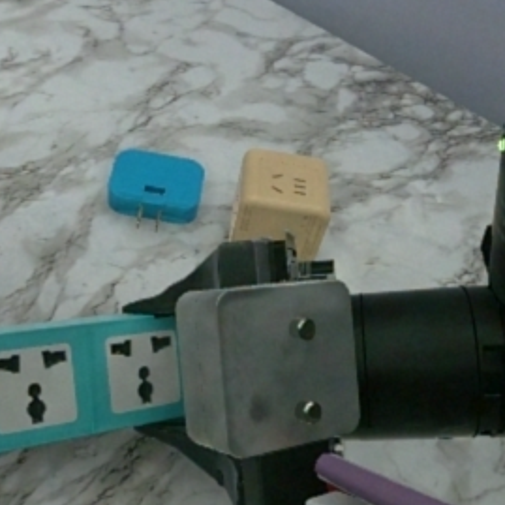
**Question:** Please estimate how far the teal power strip @ (137, 367) lies from the blue plug adapter @ (166, 186).
**Answer:** 0.198 meters

**Question:** Tell me how wide the blue plug adapter @ (166, 186) is.
**Answer:** 0.065 meters

**Question:** Next: the teal power strip @ (137, 367) or the blue plug adapter @ (166, 186), which is closer to the camera?
**Answer:** the teal power strip

